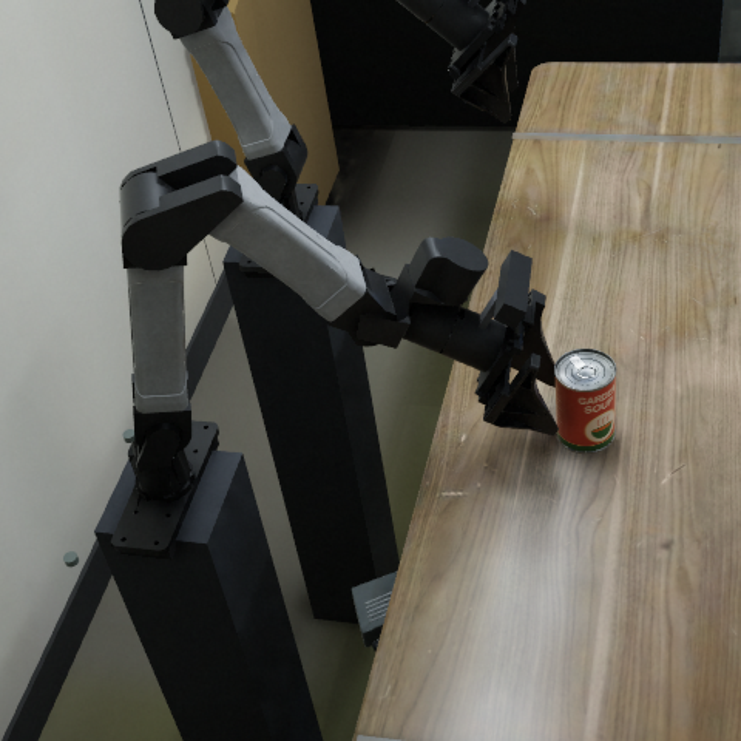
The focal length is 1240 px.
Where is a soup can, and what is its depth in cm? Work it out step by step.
Location: (593, 374)
Opposite edges: (585, 349), (585, 453)
Size in the image = 453 - 349 = 104 px
Real size: about 11.9 cm
Depth = focal length * real size / size in the image = 1240 * 11.9 / 104 = 141.9 cm
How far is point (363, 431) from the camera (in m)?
2.060
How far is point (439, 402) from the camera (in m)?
2.735
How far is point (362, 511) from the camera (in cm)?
209.5
